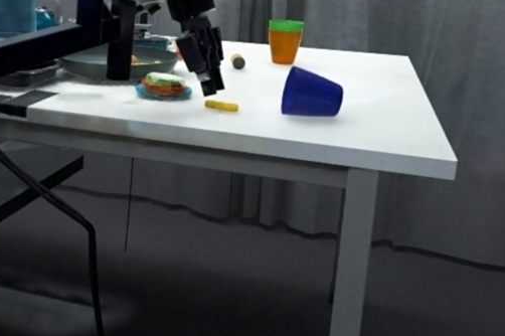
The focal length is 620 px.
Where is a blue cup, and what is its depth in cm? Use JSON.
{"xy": [303, 91], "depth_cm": 92.5}
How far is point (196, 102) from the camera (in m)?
1.03
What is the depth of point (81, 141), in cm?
94.8
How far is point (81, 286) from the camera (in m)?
1.84
